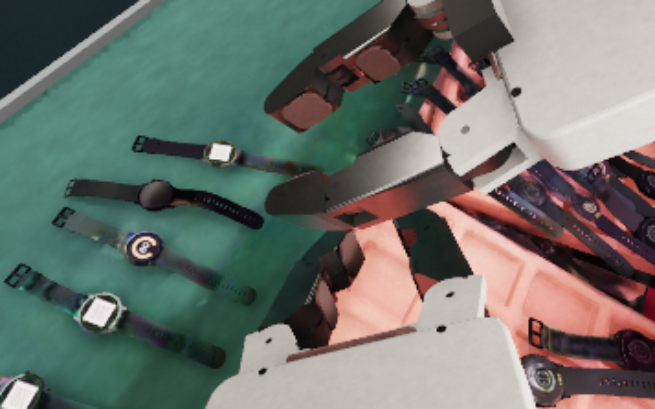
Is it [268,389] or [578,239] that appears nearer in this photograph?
[268,389]

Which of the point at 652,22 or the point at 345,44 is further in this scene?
the point at 345,44

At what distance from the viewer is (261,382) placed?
0.252 meters

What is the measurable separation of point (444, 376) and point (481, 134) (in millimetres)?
109

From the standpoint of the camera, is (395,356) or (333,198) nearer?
(395,356)

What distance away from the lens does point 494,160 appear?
0.777 ft

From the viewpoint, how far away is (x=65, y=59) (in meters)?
0.674

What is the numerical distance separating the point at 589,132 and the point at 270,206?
0.187 metres

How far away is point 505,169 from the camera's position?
245mm

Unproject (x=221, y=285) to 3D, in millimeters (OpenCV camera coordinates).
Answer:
(-121, 91, 561)

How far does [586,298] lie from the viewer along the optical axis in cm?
47.6

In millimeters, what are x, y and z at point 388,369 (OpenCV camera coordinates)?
(27, 73, 222)

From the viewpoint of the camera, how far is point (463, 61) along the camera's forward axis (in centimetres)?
70.1

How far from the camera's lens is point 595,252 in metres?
0.556

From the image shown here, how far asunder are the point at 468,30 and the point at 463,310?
0.134m

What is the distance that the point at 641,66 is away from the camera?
0.618 ft

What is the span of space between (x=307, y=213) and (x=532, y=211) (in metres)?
0.373
